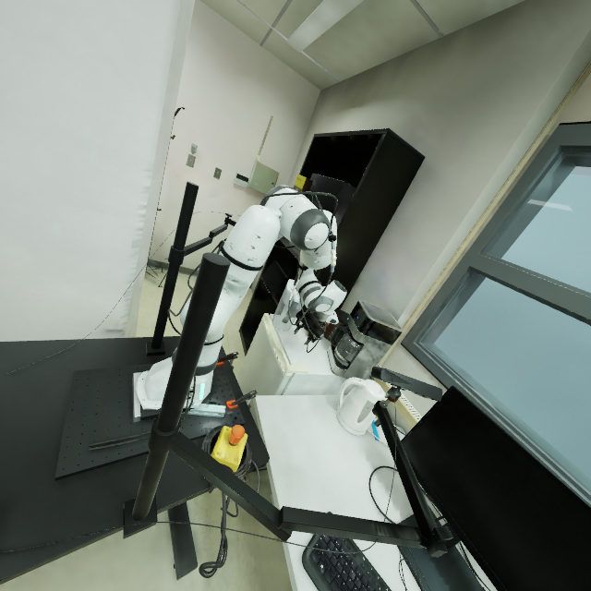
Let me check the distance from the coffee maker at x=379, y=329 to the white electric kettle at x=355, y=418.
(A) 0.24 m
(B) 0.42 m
(B)
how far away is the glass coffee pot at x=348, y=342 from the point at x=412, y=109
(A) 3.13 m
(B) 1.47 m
(B)
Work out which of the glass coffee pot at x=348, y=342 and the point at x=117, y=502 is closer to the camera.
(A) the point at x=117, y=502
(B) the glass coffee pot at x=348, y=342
(A)
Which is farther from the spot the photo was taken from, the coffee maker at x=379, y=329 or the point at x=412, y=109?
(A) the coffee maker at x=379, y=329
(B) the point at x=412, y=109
(B)
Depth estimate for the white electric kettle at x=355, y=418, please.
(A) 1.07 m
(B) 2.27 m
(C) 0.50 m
(A)
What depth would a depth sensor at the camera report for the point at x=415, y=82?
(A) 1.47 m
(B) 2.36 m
(A)
